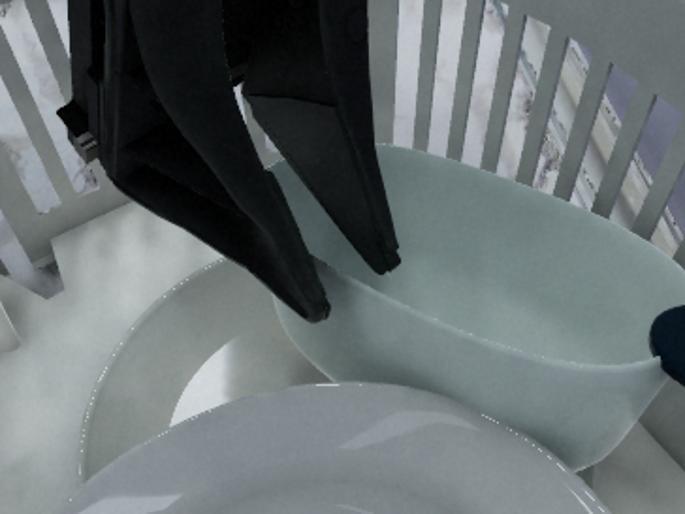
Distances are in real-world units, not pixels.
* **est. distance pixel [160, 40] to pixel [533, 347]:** 19.6 cm
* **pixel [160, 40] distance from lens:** 18.7 cm
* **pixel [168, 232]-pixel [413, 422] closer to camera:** Pixel [413, 422]
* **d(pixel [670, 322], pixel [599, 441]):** 4.2 cm
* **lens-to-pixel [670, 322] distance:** 24.6 cm
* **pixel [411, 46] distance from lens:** 51.5 cm
